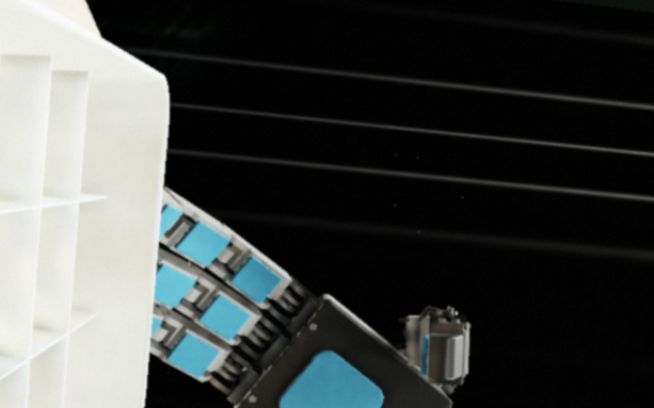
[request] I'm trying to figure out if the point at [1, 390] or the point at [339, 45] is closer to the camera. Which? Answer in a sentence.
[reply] From the camera's viewpoint, the closer of the point at [1, 390] and the point at [339, 45] is the point at [1, 390].
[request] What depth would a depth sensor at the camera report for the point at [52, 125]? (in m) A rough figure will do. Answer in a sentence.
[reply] The range from the camera to the point at [52, 125] is 0.4 metres.
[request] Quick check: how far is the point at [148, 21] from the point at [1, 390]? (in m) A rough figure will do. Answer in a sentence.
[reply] The point at [148, 21] and the point at [1, 390] sit about 1.6 metres from each other.
